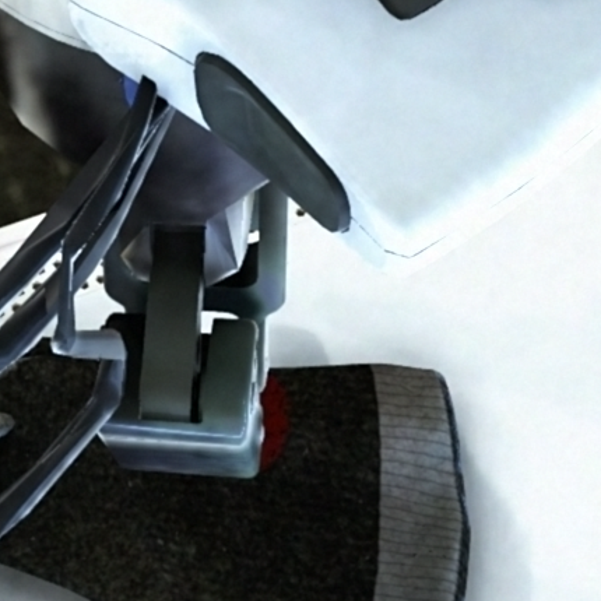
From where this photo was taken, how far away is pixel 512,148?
About 17.6 inches
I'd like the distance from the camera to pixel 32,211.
About 61.0 inches
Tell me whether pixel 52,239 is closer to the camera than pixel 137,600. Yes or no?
Yes
